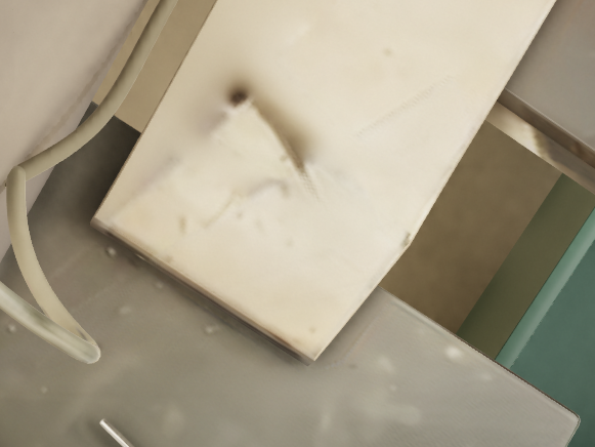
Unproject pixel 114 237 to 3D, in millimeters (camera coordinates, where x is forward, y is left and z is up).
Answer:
(865, 72, -5)

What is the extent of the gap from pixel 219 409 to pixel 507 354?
543mm

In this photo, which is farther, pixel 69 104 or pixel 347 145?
pixel 347 145

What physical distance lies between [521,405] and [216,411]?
125mm

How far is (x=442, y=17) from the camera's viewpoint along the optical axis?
901mm

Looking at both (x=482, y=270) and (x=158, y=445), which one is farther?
(x=482, y=270)

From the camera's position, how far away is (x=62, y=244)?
0.866 m

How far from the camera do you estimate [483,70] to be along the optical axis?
2.950 feet

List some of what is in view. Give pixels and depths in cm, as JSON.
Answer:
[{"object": "cream rectangular panel", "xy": [359, 83], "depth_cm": 88.8}]

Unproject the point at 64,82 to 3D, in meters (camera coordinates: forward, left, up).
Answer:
(0.757, 0.081, 0.049)

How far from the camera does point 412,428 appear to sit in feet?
2.875

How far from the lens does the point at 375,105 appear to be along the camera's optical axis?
34.93 inches

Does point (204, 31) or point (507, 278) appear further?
point (507, 278)

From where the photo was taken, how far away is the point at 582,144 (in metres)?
0.917

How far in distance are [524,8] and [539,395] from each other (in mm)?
159

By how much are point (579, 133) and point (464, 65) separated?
59 mm

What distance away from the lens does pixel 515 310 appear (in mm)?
1445

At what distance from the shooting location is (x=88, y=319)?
86.2 centimetres
